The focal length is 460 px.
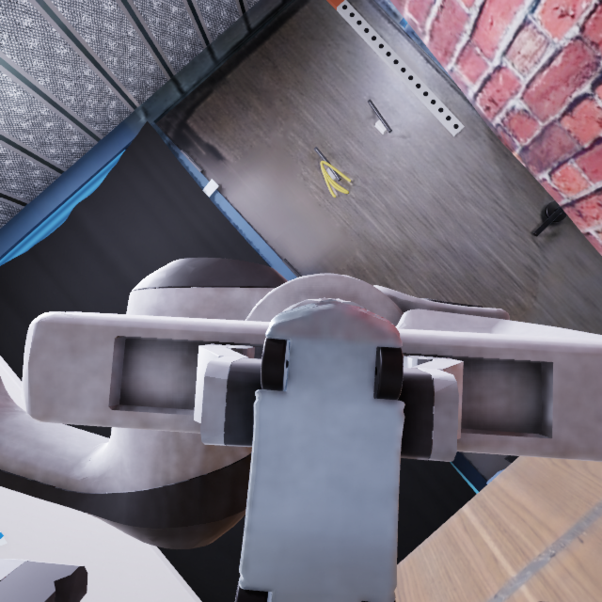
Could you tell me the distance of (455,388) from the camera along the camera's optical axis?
9.4cm

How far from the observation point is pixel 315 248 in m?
1.889

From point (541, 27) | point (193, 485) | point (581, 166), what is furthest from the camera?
point (581, 166)

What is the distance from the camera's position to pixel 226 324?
5.71 inches

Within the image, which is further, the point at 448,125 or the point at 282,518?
the point at 448,125

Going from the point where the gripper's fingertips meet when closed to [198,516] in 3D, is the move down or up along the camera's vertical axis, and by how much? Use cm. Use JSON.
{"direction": "down", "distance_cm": 6.7}

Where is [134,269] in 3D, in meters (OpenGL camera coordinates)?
(-0.657, 0.124, -1.819)

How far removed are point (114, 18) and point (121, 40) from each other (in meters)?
0.095

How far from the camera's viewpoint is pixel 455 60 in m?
0.888

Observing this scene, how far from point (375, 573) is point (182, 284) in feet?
0.723

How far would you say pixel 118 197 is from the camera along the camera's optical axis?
1.854m

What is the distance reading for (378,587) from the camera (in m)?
0.082

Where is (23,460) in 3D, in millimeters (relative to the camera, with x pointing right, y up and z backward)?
(-172, -99, -287)

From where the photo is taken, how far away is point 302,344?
0.085 meters

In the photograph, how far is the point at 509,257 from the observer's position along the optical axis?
6.156 feet

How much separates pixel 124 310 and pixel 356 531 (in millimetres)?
1893

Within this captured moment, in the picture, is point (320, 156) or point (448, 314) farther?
point (320, 156)

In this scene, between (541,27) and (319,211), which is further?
(319,211)

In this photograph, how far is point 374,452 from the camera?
0.084 meters

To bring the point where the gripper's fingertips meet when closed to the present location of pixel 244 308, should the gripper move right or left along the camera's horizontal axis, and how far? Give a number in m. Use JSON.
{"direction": "left", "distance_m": 0.035}

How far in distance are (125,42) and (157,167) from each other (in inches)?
17.42

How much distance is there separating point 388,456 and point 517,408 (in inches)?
3.14

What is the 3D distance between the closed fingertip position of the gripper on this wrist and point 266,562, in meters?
0.012

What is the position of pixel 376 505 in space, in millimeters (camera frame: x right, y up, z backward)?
(14, -37, -83)

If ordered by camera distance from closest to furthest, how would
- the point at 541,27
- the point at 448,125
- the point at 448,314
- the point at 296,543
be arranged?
the point at 296,543
the point at 448,314
the point at 541,27
the point at 448,125

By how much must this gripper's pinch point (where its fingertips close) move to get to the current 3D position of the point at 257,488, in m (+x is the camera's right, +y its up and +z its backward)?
(-0.008, 0.022, -0.002)

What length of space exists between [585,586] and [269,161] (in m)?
1.736
